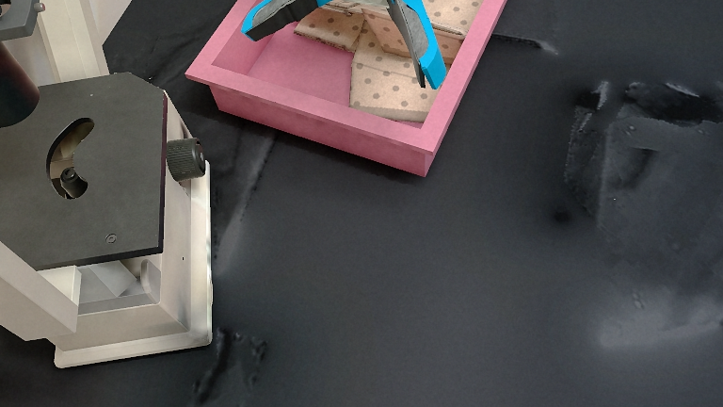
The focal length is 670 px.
depth at point (215, 100) (centimetres):
83.5
the tub at (237, 78) distance from lens (centimetres):
74.8
depth to point (308, 309) (centimetres):
68.5
closer one (point (530, 292), point (512, 24)):
point (530, 292)
camera-to-point (306, 256) distance (centimetres):
71.6
line length point (530, 292) to the tub at (237, 78) (centimetres):
39.2
